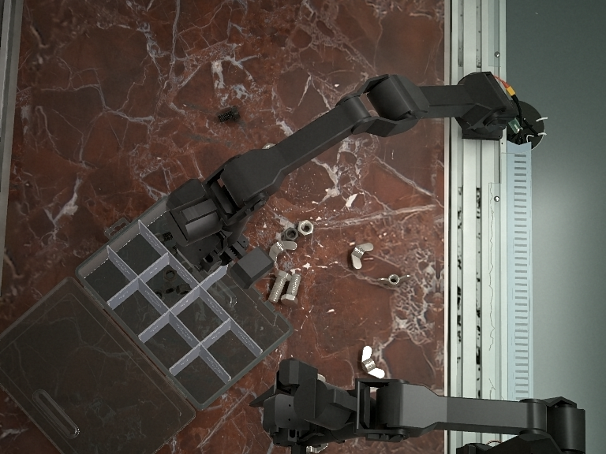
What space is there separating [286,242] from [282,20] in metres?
0.390

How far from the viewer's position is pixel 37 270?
351.4 centimetres

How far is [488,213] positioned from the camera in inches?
141.41

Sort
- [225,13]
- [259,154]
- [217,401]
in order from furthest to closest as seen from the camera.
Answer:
[225,13] > [217,401] > [259,154]

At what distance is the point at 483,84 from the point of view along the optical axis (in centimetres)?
350.6

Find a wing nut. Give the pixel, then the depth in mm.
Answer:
(358, 253), 3537 mm

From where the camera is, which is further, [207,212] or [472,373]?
[472,373]

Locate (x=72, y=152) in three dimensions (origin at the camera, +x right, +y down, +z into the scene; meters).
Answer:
(-0.368, -0.119, 3.585)

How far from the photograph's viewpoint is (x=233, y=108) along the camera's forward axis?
3.605 m

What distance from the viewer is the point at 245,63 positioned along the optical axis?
3.657 m

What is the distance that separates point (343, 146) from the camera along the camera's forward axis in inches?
142.42

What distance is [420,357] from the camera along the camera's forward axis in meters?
3.504

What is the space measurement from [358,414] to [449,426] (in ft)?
0.406

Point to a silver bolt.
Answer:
(293,281)

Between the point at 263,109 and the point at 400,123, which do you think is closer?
the point at 400,123

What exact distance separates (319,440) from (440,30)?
0.905 metres

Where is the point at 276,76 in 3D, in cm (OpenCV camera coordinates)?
(-4.3, -24.6, 365.2)

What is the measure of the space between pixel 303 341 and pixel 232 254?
209 millimetres

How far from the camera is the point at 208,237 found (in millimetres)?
3343
